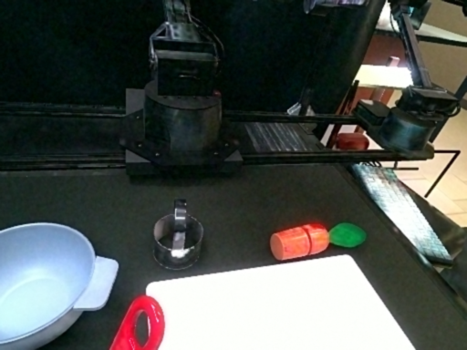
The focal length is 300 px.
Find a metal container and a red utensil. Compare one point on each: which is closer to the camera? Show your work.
Metal container: at (170, 260), depth ≈ 34.6 cm
Red utensil: at (151, 304), depth ≈ 13.3 cm
Compare the depths: 13.3 < 34.6
Answer: red utensil
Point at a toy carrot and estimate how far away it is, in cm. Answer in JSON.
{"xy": [319, 235], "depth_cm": 39.1}
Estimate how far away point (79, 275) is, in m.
0.32
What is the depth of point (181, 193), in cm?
46.5
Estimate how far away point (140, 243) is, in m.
0.38
